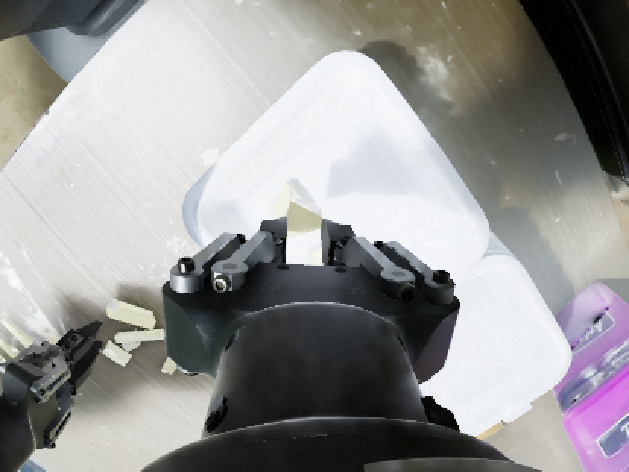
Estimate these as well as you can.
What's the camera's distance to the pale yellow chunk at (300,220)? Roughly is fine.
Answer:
About 23 centimeters.
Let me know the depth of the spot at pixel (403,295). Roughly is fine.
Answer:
About 12 centimeters.
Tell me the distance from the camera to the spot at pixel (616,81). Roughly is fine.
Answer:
About 31 centimeters.
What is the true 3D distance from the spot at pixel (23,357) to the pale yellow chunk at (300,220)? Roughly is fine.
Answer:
About 24 centimeters.
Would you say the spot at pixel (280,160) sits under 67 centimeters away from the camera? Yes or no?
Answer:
Yes.
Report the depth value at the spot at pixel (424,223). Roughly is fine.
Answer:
About 30 centimeters.
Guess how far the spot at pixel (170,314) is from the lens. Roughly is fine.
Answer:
About 12 centimeters.
